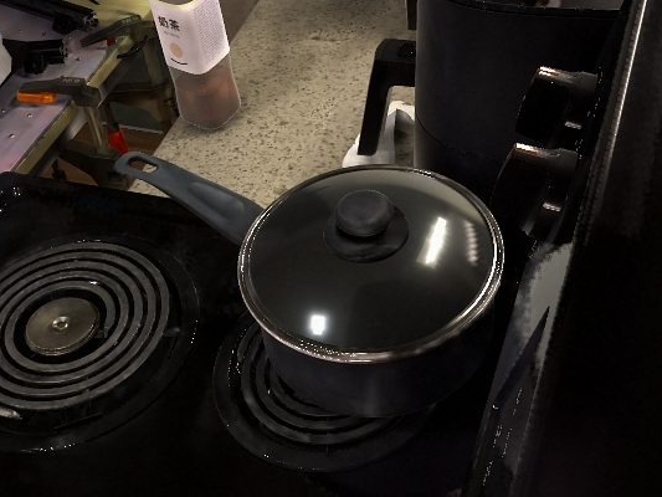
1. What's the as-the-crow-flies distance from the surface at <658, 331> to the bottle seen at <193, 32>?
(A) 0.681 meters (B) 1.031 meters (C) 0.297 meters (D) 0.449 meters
(A)
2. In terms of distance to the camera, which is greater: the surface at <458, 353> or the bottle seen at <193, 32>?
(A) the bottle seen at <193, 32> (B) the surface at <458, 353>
(A)
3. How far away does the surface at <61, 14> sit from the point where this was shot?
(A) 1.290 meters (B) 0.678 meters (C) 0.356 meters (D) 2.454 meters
(A)
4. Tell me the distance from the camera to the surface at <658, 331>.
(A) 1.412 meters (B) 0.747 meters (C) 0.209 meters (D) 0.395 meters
(D)
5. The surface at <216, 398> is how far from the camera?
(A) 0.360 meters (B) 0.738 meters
(B)
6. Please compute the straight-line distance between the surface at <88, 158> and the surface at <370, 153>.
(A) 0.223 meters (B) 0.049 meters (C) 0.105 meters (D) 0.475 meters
(D)
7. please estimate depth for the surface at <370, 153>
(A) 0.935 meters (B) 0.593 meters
(A)
